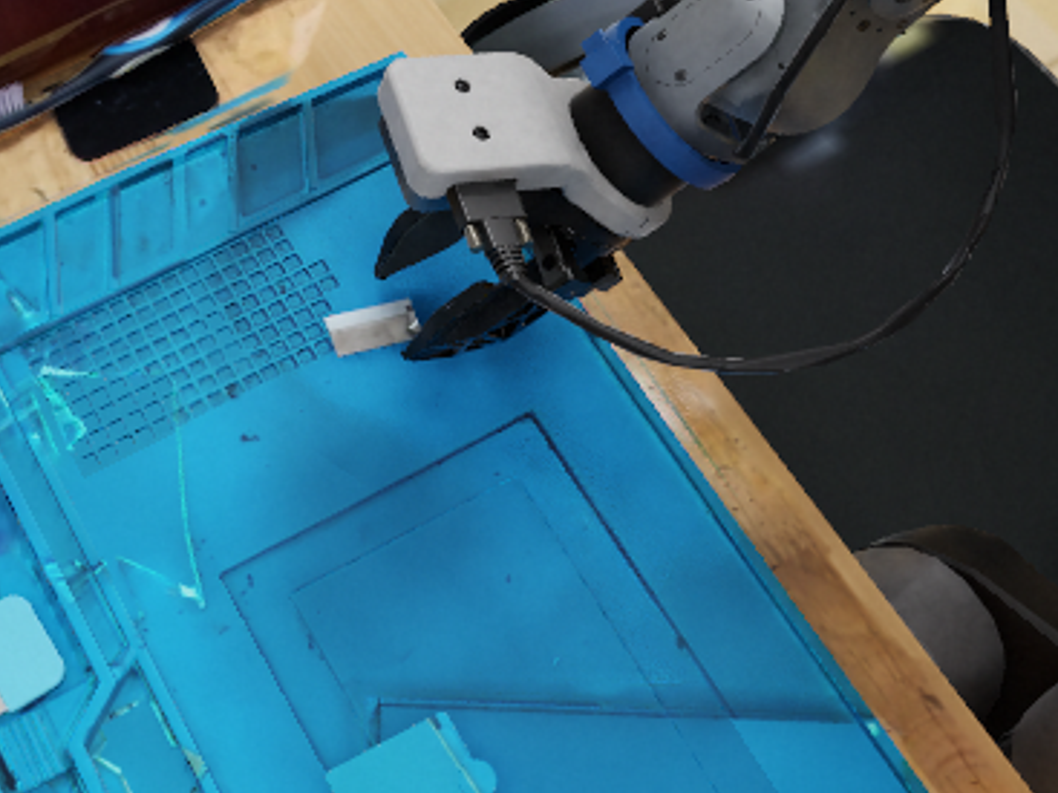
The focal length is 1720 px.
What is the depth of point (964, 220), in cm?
108.9
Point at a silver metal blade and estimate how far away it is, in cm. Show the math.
Pixel: (402, 321)
Endpoints: (331, 337), (417, 317)
Size in the image = sqrt((417 - 331)^2 + (337 - 317)^2) = 88 px
Physical size: about 3.5 cm
Distance from the camera = focal length * physical size / size in the image = 1720 * 3.5 / 88 = 68.4 cm
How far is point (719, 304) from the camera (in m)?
1.066
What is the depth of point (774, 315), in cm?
106.1
